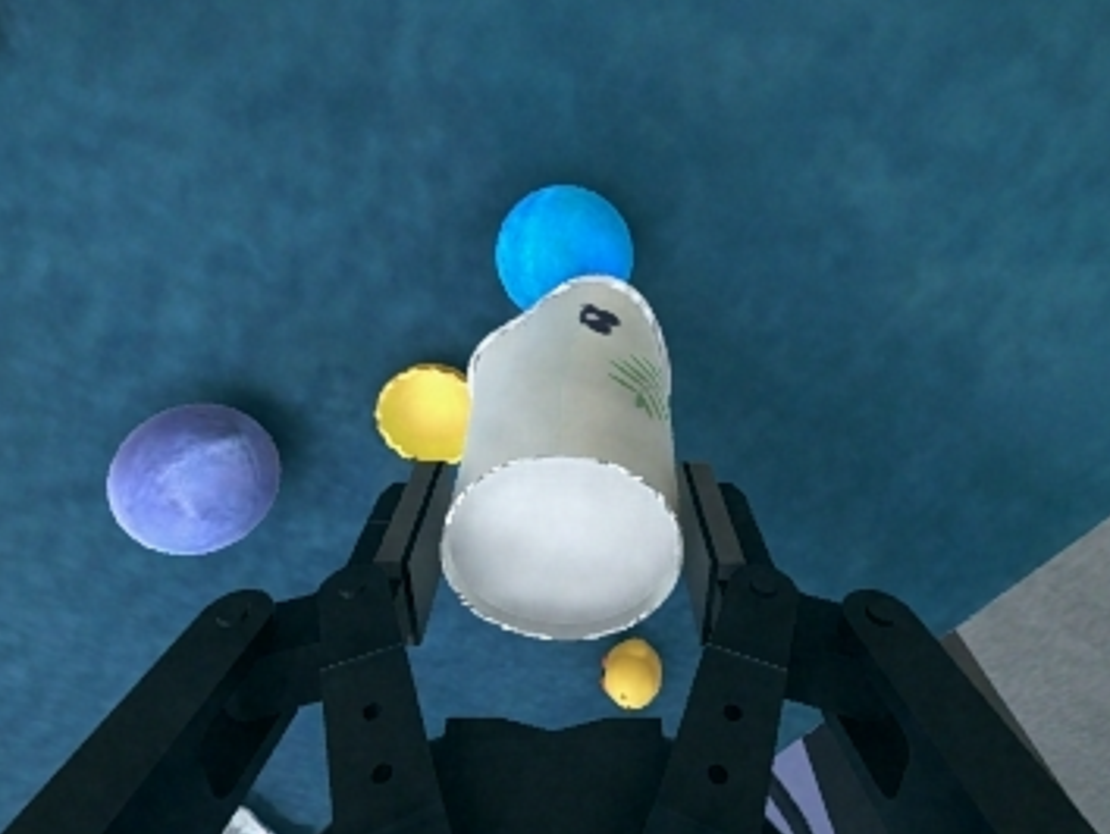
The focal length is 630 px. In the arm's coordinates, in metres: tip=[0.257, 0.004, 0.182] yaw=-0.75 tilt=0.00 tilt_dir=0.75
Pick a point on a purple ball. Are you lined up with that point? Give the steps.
Purple ball: pixel (227, 459)
Spot straight below the gripper: (569, 314)
Gap right in the picture ≈ -0.134 m
Gap up in the picture ≈ -0.044 m
Picture right, in the arm's axes = (cos(yaw), sin(yaw)) = (cos(-0.75), sin(-0.75)) = (0.732, -0.682)
Picture up, in the arm's axes = (-sin(yaw), cos(yaw)) = (0.682, 0.732)
Move = gap right × picture right + gap up × picture up = -0.134 × (0.732, -0.682) + (-0.044) × (0.682, 0.732) = (-0.128, 0.059) m
Goal = tip + move = (0.257, 0.004) + (-0.128, 0.059) = (0.129, 0.063) m
Distance to move = √((-0.128)² + 0.059²) = 0.141 m
Lined up (within 0.02 m)? 0.141 ≥ 0.02, so no
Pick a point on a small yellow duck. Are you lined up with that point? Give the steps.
Small yellow duck: pixel (631, 678)
Spot straight below the gripper: (569, 314)
Gap right in the picture ≈ 0.033 m
Gap up in the picture ≈ -0.192 m
Picture right, in the arm's axes = (cos(yaw), sin(yaw)) = (cos(-0.75), sin(-0.75)) = (0.732, -0.682)
Picture up, in the arm's axes = (-sin(yaw), cos(yaw)) = (0.682, 0.732)
Move = gap right × picture right + gap up × picture up = 0.033 × (0.732, -0.682) + (-0.192) × (0.682, 0.732) = (-0.107, -0.163) m
Goal = tip + move = (0.257, 0.004) + (-0.107, -0.163) = (0.150, -0.159) m
Distance to move = √((-0.107)² + (-0.163)²) = 0.195 m
Lined up (within 0.02 m)? 0.195 ≥ 0.02, so no
